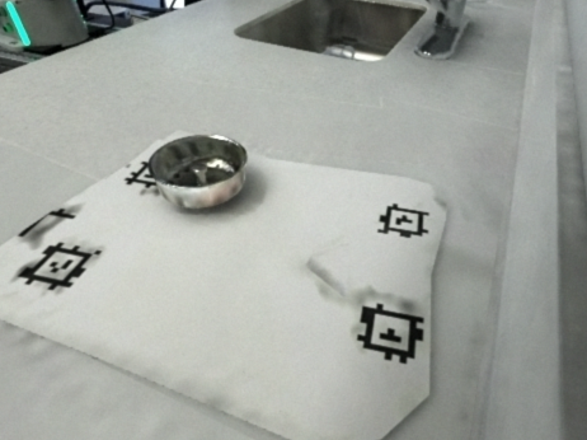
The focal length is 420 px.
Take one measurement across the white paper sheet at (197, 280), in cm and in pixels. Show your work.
True size ≈ 30.4 cm
Edges: (7, 240), (430, 329)
Apparent size = √((430 − 7)² + (329 − 240)²) = 432 px
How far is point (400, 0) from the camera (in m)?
0.91
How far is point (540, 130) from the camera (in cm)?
32.7
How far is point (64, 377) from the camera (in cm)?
23.1
